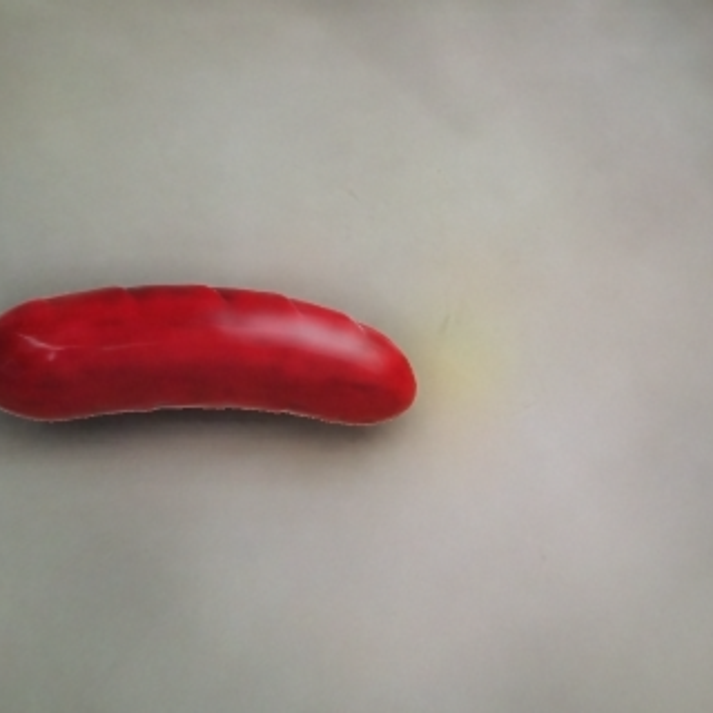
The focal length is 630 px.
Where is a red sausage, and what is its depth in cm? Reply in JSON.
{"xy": [313, 357], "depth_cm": 14.3}
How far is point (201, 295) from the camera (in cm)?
13.7
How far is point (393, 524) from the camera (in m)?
0.16
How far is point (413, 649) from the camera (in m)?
0.15
